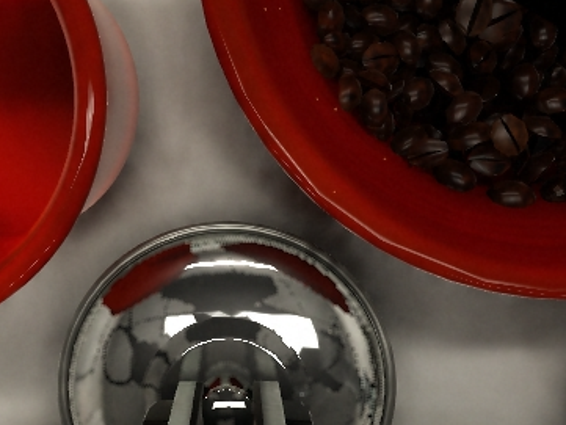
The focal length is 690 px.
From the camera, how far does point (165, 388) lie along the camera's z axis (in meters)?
0.180

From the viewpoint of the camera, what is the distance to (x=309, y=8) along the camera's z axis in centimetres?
18.3

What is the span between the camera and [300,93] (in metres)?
0.158

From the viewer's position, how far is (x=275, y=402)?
0.541 feet

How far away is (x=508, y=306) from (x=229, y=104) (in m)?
0.103

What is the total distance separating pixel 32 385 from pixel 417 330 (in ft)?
0.390

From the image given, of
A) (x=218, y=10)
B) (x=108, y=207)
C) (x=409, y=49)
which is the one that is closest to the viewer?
(x=218, y=10)

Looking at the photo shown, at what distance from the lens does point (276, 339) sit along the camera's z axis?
0.182 m

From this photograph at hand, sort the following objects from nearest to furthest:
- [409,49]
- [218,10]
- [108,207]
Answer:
[218,10], [409,49], [108,207]

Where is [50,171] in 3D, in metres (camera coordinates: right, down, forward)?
(-0.067, -0.012, 0.196)

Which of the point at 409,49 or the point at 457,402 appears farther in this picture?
the point at 457,402

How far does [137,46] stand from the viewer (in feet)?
0.634

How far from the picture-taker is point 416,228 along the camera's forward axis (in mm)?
152

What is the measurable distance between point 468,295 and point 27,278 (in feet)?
0.439

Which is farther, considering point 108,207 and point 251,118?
point 108,207

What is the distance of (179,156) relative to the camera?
0.199 meters

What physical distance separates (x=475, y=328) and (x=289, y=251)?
6.6cm

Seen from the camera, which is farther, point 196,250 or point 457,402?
point 457,402

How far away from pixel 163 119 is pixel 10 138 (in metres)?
0.045

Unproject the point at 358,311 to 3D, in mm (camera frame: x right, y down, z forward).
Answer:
(20, 27, 189)

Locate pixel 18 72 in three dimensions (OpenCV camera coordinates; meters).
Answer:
(-0.075, -0.040, 0.191)

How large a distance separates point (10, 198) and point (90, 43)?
0.095 m

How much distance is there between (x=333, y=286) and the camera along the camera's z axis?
0.187m
